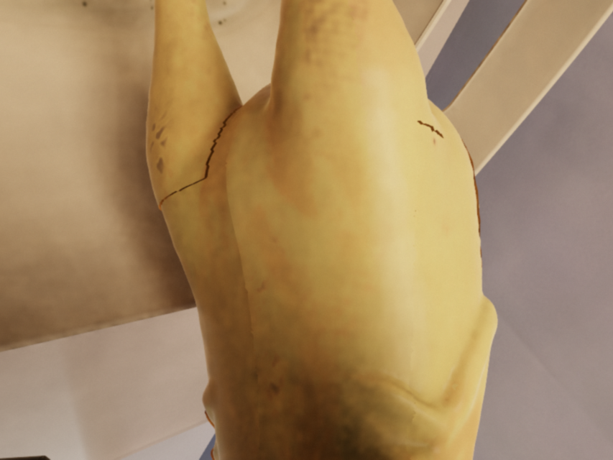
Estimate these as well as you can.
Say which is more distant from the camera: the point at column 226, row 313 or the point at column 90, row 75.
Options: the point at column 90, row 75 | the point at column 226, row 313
the point at column 90, row 75
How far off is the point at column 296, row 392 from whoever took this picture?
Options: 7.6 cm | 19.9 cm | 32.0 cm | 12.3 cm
12.3 cm
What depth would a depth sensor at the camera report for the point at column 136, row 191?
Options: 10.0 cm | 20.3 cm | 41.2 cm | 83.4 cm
20.3 cm
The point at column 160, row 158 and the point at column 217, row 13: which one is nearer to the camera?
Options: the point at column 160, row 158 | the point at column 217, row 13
the point at column 160, row 158
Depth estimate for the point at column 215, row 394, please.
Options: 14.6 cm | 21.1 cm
14.6 cm
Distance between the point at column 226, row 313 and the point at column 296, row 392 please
2.8 cm
